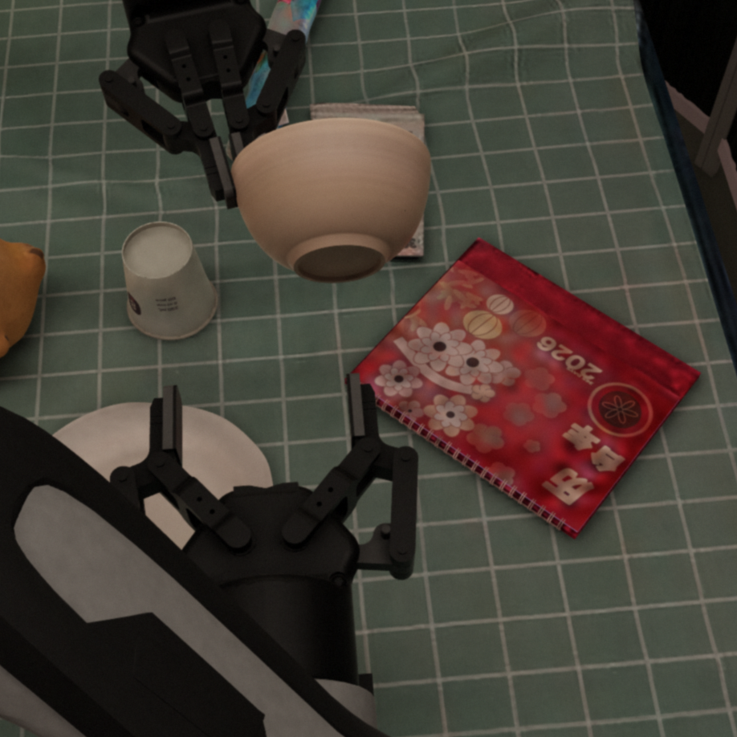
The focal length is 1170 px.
Say the depth of the beige bowl near (309, 225). Answer in a sentence.

The distance from the camera to the beige bowl near (309, 225) comes out to 63.9 cm.

Which would the camera see as farther away: the surface at (38, 671) or the white cup near (162, 301)? Answer in a sentence.

Of the surface at (38, 671) and the white cup near (162, 301), the one sitting further away is the white cup near (162, 301).

What depth does the camera see the red calendar near (553, 373) at? Answer in a sentence.

From where the picture was taken, the red calendar near (553, 373) is about 91.3 cm away.

Which of these two is further from the camera: the surface at (547, 253), the surface at (405, 718)? Answer in a sentence.

In terms of distance to the camera, between the surface at (547, 253) and the surface at (405, 718) the larger belongs to the surface at (547, 253).

The surface at (30, 99) vs the surface at (425, 507), which is nearer the lens? Answer in a sentence.

When the surface at (30, 99) and the surface at (425, 507) are compared by distance to the camera, the closer is the surface at (425, 507).

What is the distance between the camera and the surface at (104, 440)? Answer in a sentence.

As far as I can tell, the surface at (104, 440) is 88.6 cm from the camera.

What's the camera depth reading for the surface at (358, 591)? Answer in a sentence.

The distance from the camera to the surface at (358, 591) comes out to 83.8 cm.

